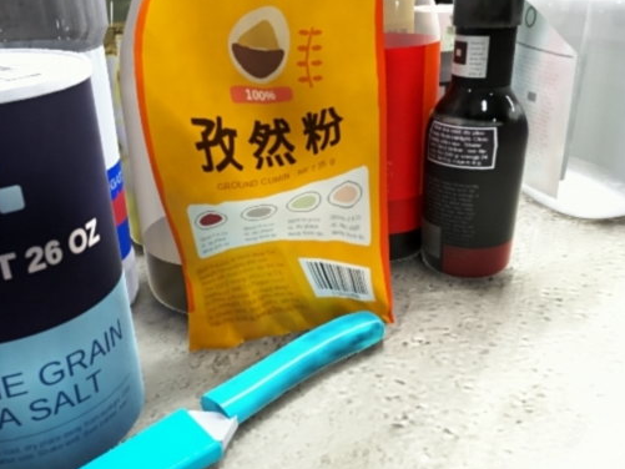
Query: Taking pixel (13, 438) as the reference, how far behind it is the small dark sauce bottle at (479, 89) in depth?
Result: 0.103 m.
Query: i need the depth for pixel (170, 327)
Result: 0.308 m.
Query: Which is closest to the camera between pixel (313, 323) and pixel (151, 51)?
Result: Pixel (151, 51).
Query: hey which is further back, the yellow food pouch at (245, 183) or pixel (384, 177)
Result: Pixel (384, 177).
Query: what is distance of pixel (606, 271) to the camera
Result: 0.350 m.
